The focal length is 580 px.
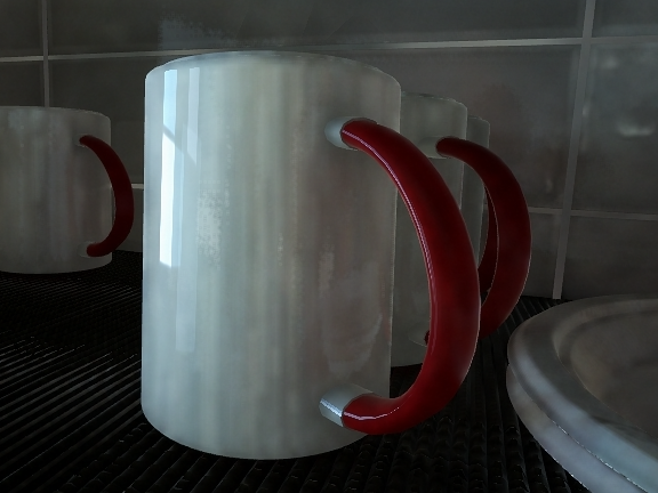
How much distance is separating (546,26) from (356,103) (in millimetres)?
261

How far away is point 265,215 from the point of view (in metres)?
0.15

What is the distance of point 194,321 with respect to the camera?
15.1cm

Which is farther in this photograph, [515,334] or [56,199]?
[56,199]

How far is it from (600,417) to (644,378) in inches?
3.53

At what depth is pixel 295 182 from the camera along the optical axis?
14.7 centimetres

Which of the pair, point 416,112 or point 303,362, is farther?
point 416,112

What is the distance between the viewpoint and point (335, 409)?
5.90 inches

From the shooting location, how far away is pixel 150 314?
0.16 metres

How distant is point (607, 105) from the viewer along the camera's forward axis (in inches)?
14.14

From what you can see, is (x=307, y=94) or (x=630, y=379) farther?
(x=630, y=379)

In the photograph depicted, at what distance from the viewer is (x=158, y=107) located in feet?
0.51

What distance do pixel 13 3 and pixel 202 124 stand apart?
43.3cm

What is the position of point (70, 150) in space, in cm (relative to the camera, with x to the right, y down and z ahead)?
(-16.6, -6.2, 35.9)

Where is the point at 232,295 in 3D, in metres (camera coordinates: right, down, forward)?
(-0.025, 0.013, 0.147)

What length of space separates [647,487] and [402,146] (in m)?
0.08

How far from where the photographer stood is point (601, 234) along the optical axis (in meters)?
0.37
